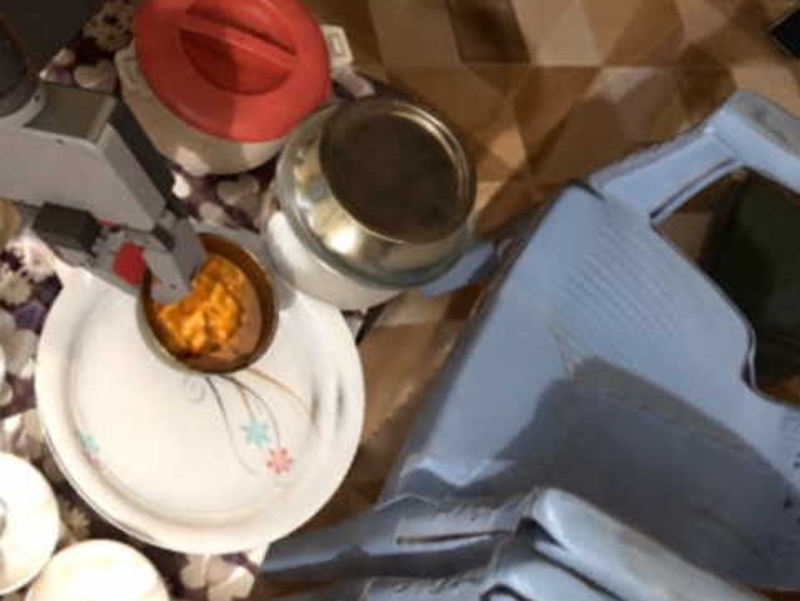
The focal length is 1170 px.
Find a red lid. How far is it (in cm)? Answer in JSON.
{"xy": [206, 34], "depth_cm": 106.9}
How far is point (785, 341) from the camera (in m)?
1.777
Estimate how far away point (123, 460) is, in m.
1.001
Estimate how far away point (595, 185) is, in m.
1.321
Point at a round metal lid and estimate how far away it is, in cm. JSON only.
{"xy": [420, 168], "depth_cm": 104.8}
